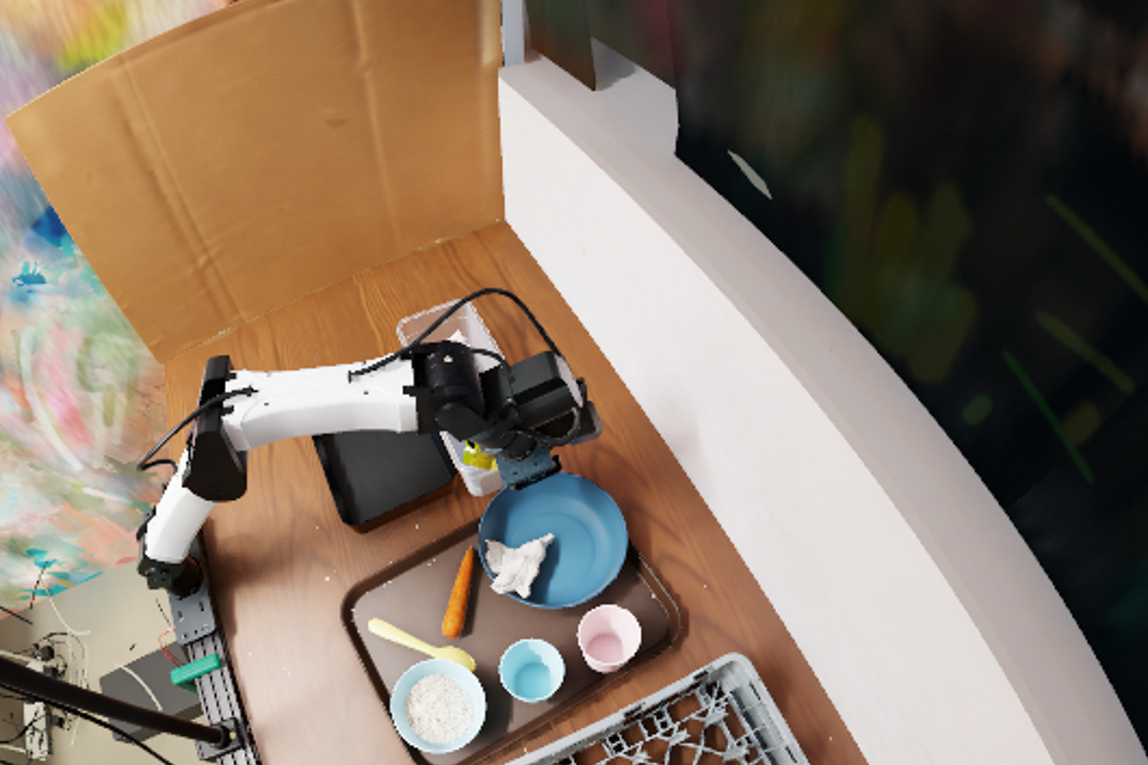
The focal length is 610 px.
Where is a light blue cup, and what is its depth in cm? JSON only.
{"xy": [523, 675], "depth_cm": 76.5}
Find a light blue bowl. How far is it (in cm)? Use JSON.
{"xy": [440, 666], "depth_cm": 74.1}
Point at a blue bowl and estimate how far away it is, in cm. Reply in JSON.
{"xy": [568, 506], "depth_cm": 88.8}
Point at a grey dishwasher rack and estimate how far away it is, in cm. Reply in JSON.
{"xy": [780, 761], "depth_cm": 69.0}
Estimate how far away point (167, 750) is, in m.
1.330
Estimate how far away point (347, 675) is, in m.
0.763
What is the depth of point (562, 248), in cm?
102.4
